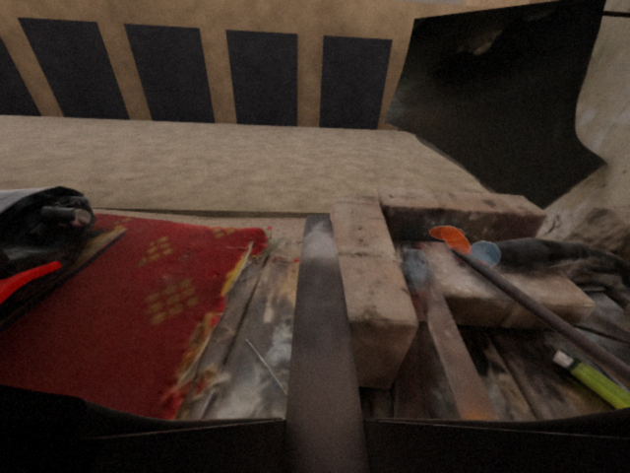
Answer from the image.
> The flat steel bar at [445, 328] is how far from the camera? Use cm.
19.9
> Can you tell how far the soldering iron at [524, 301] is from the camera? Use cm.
21.6
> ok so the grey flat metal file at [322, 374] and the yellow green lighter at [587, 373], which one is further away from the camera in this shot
yellow green lighter
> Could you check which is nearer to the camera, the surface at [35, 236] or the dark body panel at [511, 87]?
surface at [35, 236]
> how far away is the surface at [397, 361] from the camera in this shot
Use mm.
187
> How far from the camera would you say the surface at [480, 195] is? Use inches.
13.0
